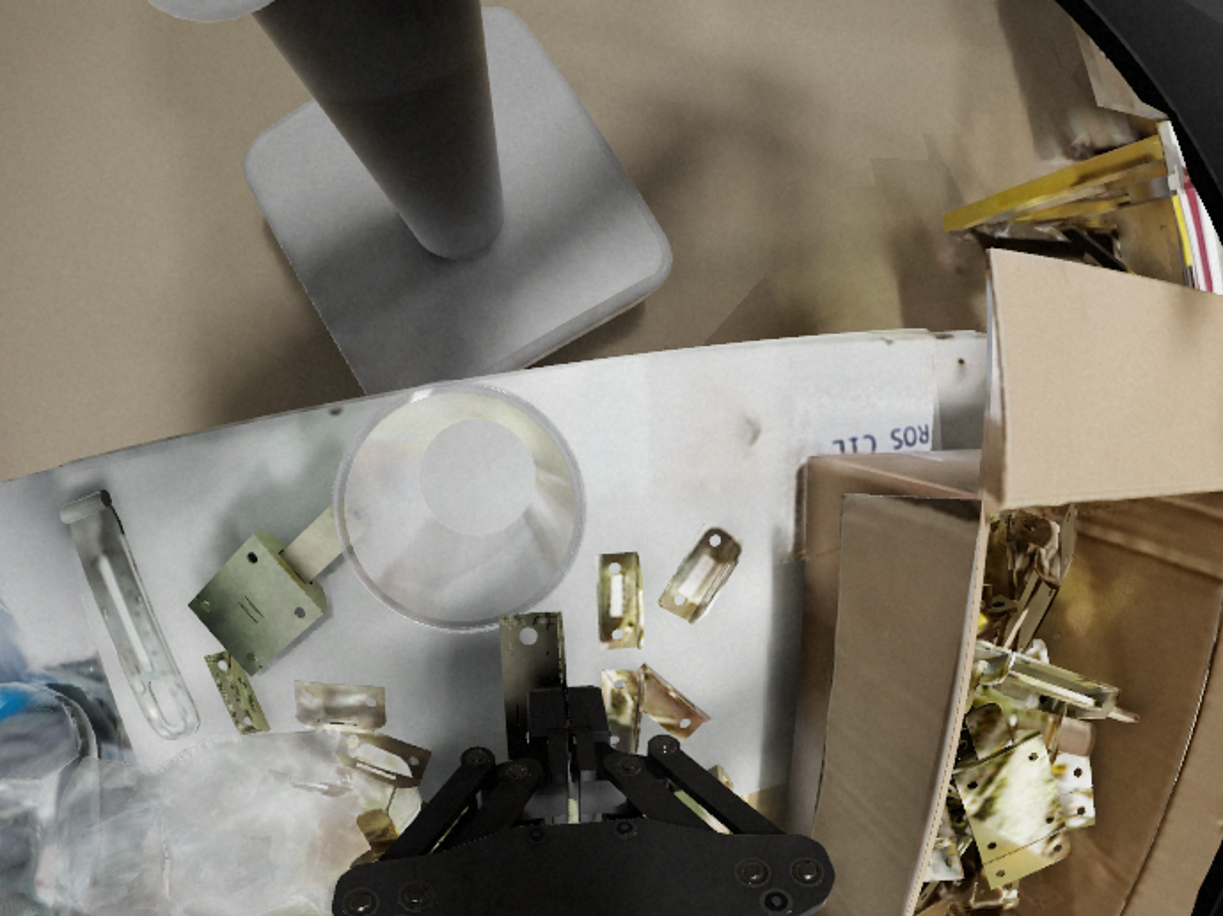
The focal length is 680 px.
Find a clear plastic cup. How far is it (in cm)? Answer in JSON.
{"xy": [414, 492], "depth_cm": 24.7}
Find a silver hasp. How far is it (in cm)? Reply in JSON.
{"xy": [139, 668], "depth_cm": 26.1}
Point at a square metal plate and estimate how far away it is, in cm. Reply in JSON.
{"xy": [256, 615], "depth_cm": 24.5}
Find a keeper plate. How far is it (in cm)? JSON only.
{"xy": [613, 588], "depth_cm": 26.5}
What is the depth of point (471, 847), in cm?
11.4
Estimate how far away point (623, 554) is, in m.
0.26
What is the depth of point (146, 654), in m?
0.26
